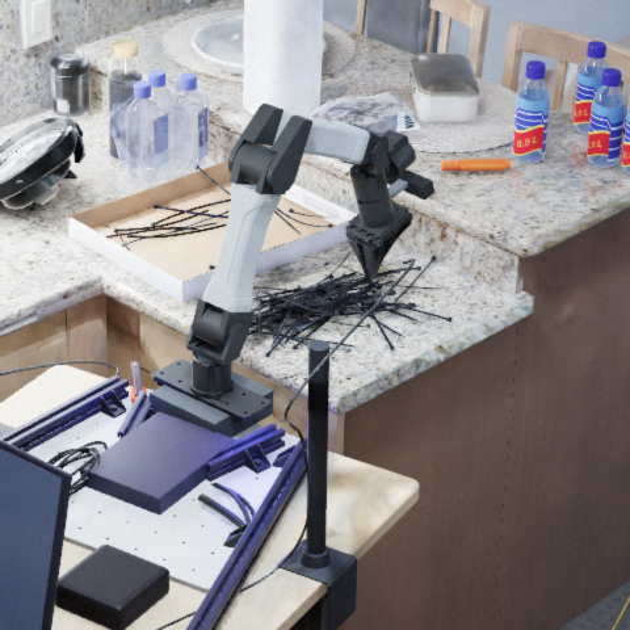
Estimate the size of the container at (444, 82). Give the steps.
Actual size: about 13.7 cm
Opposite edges: (411, 88), (479, 88)
Apparent size = 479 - 411 = 68 px
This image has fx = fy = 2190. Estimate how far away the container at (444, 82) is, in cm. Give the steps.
Distance = focal length * actual size / apparent size = 2190 * 13.7 / 68 = 441.2 cm
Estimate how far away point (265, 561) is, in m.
3.20
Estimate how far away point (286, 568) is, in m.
3.18
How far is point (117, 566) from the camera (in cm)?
310.1
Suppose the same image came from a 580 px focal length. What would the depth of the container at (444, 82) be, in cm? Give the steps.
Distance = focal length * actual size / apparent size = 580 * 13.7 / 68 = 116.9 cm
